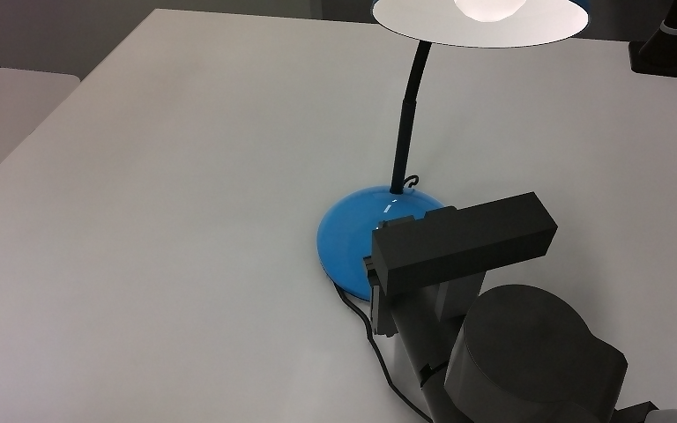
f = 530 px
What distance is the lamp power cord located at 353,306 from the camera at? The camera sees the lamp power cord located at 353,306 at a depth of 47.2cm.
depth of point 566,369 Along the camera's viewing axis, point 566,369 is 22.6cm out.
Where along the depth axis is point 100,136, counting from the camera? In camera coordinates, point 100,136 has a depth of 67.1cm.
Say which is more distant from the camera: point 436,409 or point 295,154. Of point 436,409 and point 295,154, the more remote from the camera is point 295,154.
What's the depth of point 398,256 in this frame? The image puts point 398,256 at a depth of 25.9cm.
Which is further off, point 666,243 or point 92,49? Seen from the camera, of point 666,243 and point 92,49 the further one is point 92,49.
